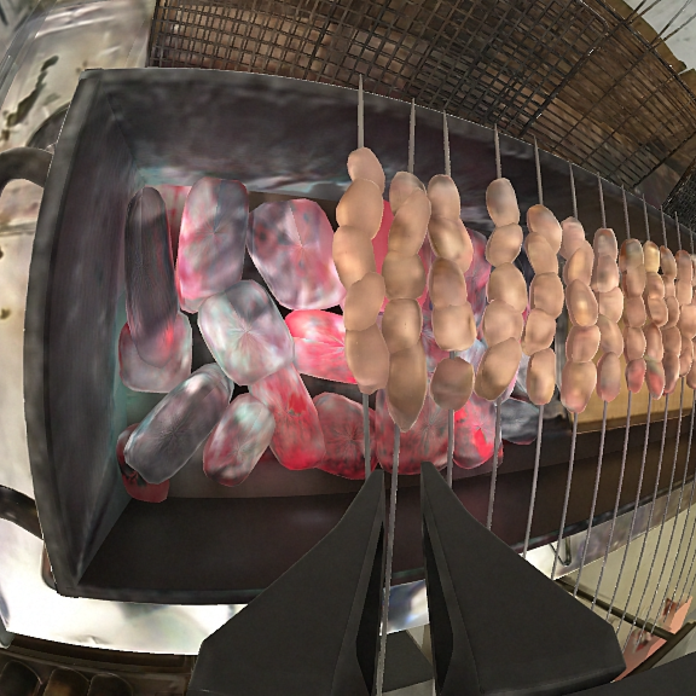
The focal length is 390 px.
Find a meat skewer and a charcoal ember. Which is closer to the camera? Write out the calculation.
Meat skewer: pixel (367, 372), depth ≈ 11.8 cm
Charcoal ember: pixel (213, 238), depth ≈ 16.2 cm
Depths: 11.8 < 16.2
Answer: meat skewer
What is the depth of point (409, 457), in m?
0.201
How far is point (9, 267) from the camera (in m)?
0.253
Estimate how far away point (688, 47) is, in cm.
32.6
